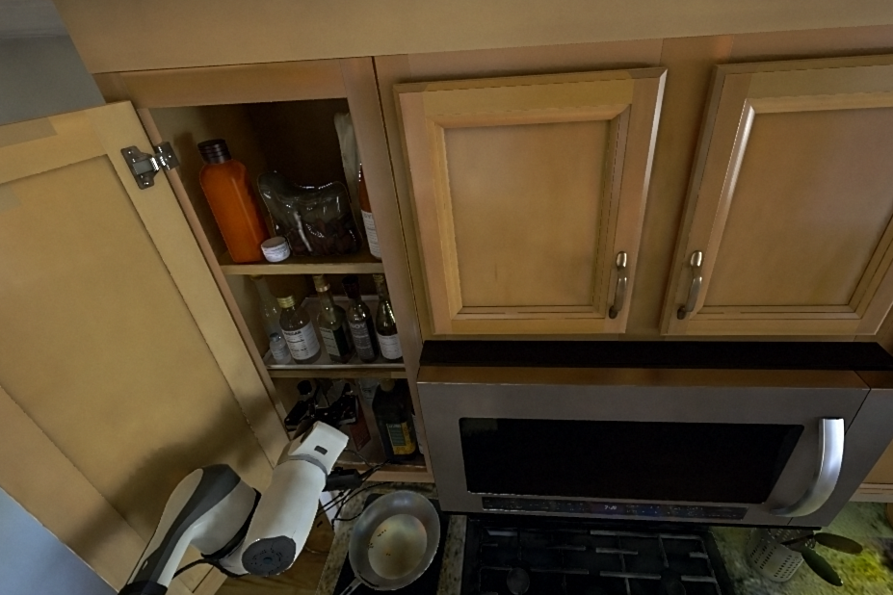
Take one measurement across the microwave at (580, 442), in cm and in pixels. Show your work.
Actual span ≈ 66.0 cm
Edges: (426, 440), (842, 446)
Span in the image = √((842 − 426)² + (446 − 440)²) = 416 px
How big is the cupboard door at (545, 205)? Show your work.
Actual span ≈ 32.1 cm
Edges: (413, 214), (646, 199)
Span in the image = √((646 − 413)² + (214 − 199)²) = 233 px
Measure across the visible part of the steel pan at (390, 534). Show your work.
Actual span ≈ 21.4 cm
Edges: (348, 551), (414, 580)
Span in the image = √((414 − 348)² + (580 − 551)²) = 72 px
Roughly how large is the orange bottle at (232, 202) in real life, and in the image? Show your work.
Actual span ≈ 17.2 cm
Edges: (218, 163), (255, 260)
Span in the image = √((255 − 218)² + (260 − 163)²) = 104 px
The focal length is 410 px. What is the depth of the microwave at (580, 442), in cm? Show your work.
Depth = focal length × actual span ÷ span in the image = 410 × 66.0 ÷ 416 = 65.0 cm
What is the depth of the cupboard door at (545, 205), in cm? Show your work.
Depth = focal length × actual span ÷ span in the image = 410 × 32.1 ÷ 233 = 56.5 cm
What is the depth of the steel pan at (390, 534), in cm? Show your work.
Depth = focal length × actual span ÷ span in the image = 410 × 21.4 ÷ 72 = 121.9 cm
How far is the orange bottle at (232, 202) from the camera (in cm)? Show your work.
Depth = focal length × actual span ÷ span in the image = 410 × 17.2 ÷ 104 = 67.8 cm
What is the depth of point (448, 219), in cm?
59.9
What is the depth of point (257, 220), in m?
0.72
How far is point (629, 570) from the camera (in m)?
1.23
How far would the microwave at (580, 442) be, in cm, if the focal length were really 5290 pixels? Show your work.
Depth = focal length × actual span ÷ span in the image = 5290 × 66.0 ÷ 416 = 839.3 cm
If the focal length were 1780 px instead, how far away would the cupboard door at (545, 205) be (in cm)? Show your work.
Depth = focal length × actual span ÷ span in the image = 1780 × 32.1 ÷ 233 = 245.2 cm
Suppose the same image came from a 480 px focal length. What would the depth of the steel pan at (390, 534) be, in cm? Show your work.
Depth = focal length × actual span ÷ span in the image = 480 × 21.4 ÷ 72 = 142.7 cm
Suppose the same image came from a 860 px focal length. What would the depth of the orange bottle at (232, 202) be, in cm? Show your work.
Depth = focal length × actual span ÷ span in the image = 860 × 17.2 ÷ 104 = 142.2 cm
